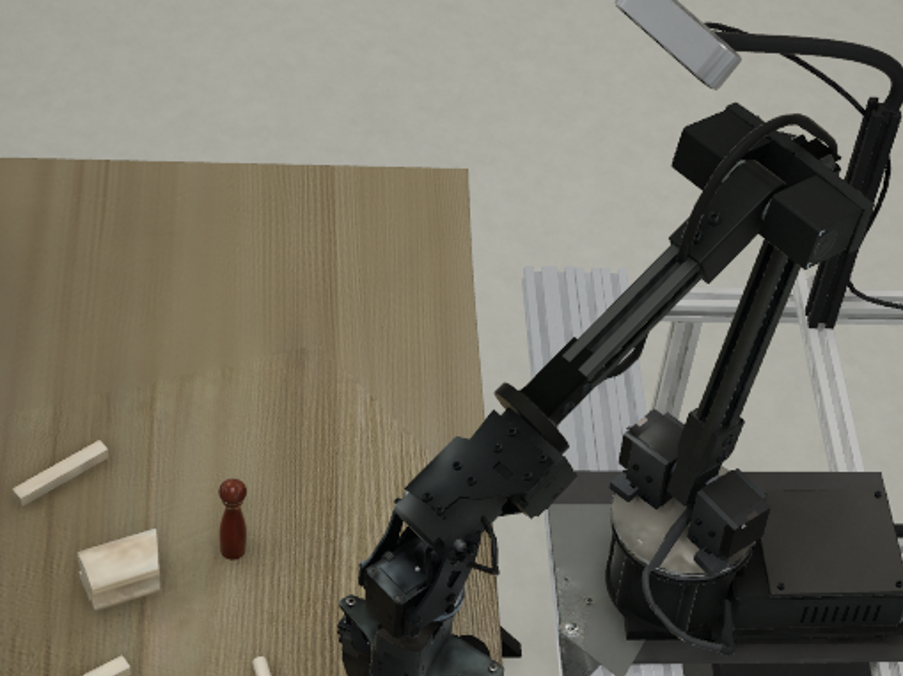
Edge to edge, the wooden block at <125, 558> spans 0.2 ft.
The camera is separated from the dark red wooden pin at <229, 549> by 4.6 ft.
